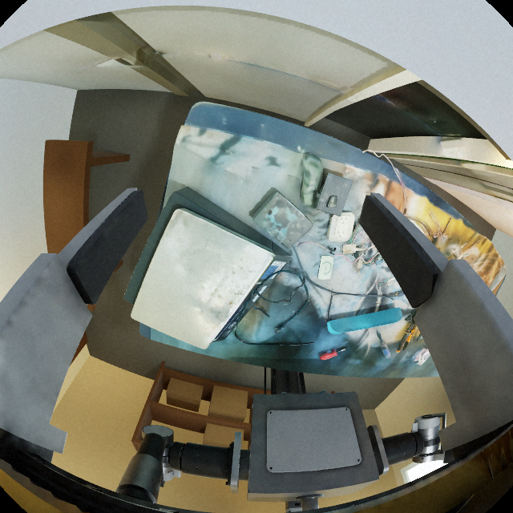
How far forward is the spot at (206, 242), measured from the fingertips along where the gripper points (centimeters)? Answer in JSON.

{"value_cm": 30.7}

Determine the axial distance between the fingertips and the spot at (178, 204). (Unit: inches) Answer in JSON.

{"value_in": 13.8}

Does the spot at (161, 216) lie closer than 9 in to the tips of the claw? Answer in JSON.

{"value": false}

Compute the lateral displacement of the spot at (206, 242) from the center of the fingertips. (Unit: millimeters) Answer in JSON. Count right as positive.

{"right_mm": -93}

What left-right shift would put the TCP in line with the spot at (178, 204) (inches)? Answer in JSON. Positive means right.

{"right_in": -6.0}

